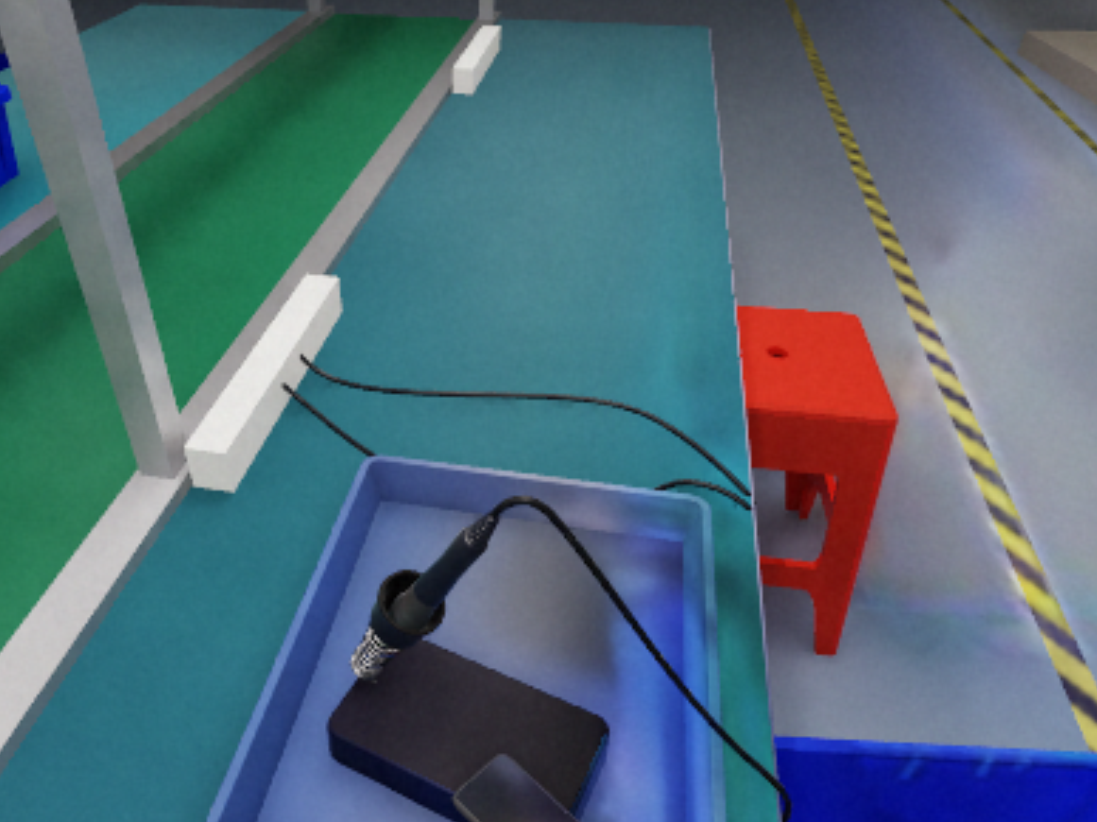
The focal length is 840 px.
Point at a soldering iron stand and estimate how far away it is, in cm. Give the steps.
Location: (401, 701)
Opposite edges: (354, 654), (597, 781)
Apparent span = √((597 - 354)² + (781 - 654)²) = 274 px
Real span ≈ 15.6 cm
Depth = focal length × real span / apparent span = 840 × 15.6 / 274 = 47.8 cm
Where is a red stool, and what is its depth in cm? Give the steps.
Location: (829, 361)
Opposite edges: (812, 312), (841, 637)
Apparent span = √((841 - 812)² + (637 - 312)²) = 326 px
Real span ≈ 52.2 cm
Depth = focal length × real span / apparent span = 840 × 52.2 / 326 = 134.5 cm
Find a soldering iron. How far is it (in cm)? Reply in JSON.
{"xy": [406, 607], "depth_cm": 44.5}
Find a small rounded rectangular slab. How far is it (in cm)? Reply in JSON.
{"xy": [500, 800], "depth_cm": 45.8}
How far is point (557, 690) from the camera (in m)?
0.550
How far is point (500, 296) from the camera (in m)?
0.952
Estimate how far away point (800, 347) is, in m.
1.269
